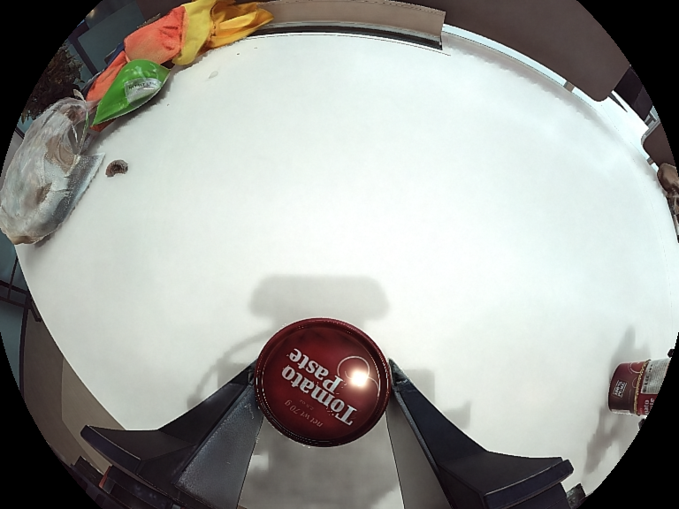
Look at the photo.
<question>Distance between end-effector fingertips and the green packet located at (141, 83) in cm?</question>
<answer>42.2 centimetres</answer>
<question>For alignment with the plastic bag located at (80, 177), is a rightward move of the end effector required?</question>
<answer>no</answer>
<question>Based on the wrist camera, what up or down move of the end effector aligns it with the plastic bag located at (80, 177) in cm?</question>
<answer>12.1 centimetres up</answer>
